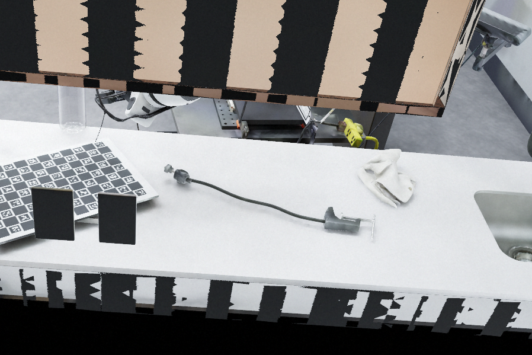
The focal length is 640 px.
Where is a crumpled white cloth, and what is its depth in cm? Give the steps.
Location: (393, 185)
Edges: (373, 157), (409, 199)
Size in the image = √((409 − 373)² + (199 − 157)²) = 55 px
True size ≈ 15.1 cm
Depth = focal length × true size / size in the image = 640 × 15.1 / 55 = 175.7 cm
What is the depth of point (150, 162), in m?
1.648
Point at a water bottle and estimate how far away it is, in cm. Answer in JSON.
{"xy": [74, 114], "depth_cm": 166.7}
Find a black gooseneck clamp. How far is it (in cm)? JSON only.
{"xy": [183, 177], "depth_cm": 156.1}
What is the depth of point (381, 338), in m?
1.338
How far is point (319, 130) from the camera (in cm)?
195.9
